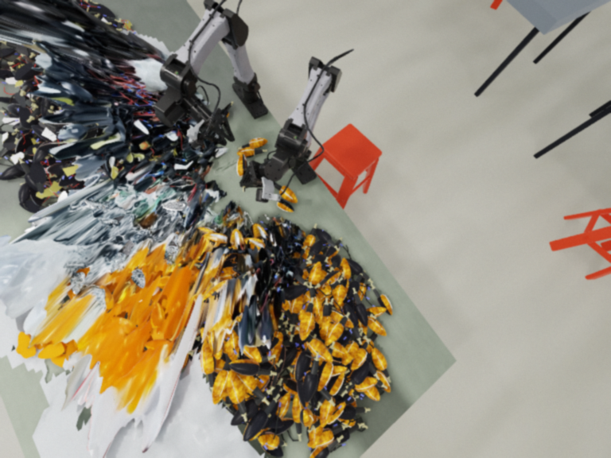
The difference in camera distance, the point at (28, 199) minus the point at (61, 138), is 142 mm.
The camera is separated from the point at (25, 138) by 952 mm.
The point at (347, 356) is at a depth of 831 mm.
The distance of the point at (25, 138) from the point at (260, 196) is about 818 mm.
Seen from the camera, the point at (40, 227) lies at a depth of 926 mm.
The photo places the point at (260, 196) at a depth of 892 mm.
Judging by eye, the point at (282, 233) is 1056 mm from the camera.
The estimated distance from the point at (347, 356) to the point at (40, 227) is 1054 mm.
